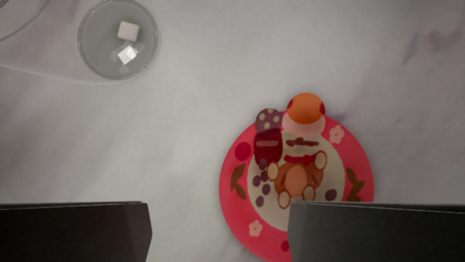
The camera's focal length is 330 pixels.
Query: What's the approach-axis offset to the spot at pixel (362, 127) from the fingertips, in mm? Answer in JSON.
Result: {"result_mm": 146}
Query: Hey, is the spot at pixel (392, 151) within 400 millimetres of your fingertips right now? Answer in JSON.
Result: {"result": true}
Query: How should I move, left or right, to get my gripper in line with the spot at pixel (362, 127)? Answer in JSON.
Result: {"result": "right"}
